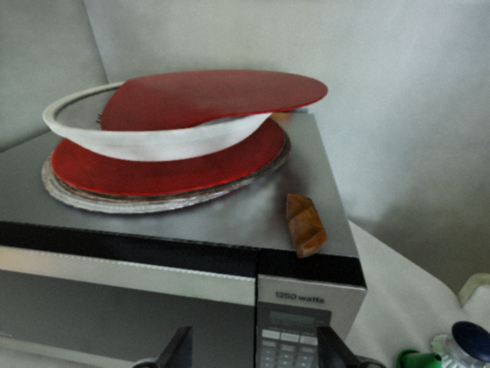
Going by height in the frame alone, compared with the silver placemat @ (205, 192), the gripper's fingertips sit lower.
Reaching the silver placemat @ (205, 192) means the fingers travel 0.05 m to the left, 0.10 m up and 0.13 m forward.
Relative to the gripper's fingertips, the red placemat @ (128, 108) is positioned 0.18 m to the left, 0.23 m up and 0.19 m forward.
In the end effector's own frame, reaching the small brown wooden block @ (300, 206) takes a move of 0.05 m to the right, 0.08 m up and 0.10 m forward.
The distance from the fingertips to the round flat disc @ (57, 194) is 0.29 m.
